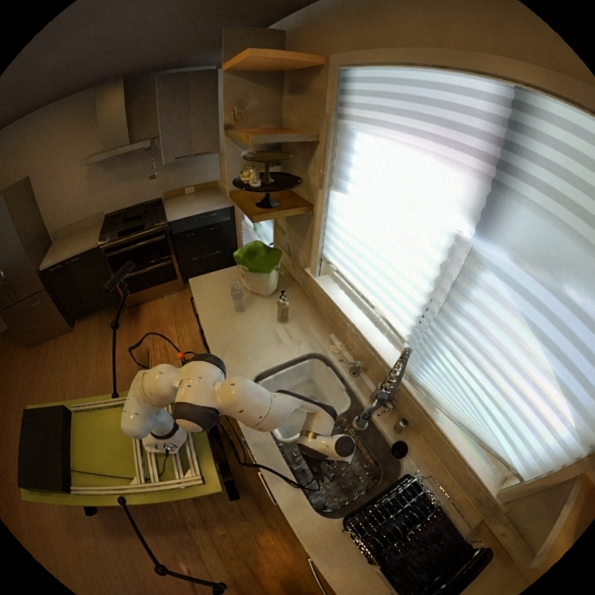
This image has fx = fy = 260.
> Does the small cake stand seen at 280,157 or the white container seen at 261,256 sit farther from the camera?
the white container
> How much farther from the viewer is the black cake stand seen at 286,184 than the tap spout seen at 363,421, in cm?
32.4 centimetres
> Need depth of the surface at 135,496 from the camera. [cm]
70.7 centimetres
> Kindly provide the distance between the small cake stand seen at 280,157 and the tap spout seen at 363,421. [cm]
104.5 centimetres
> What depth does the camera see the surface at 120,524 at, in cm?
97.2 centimetres
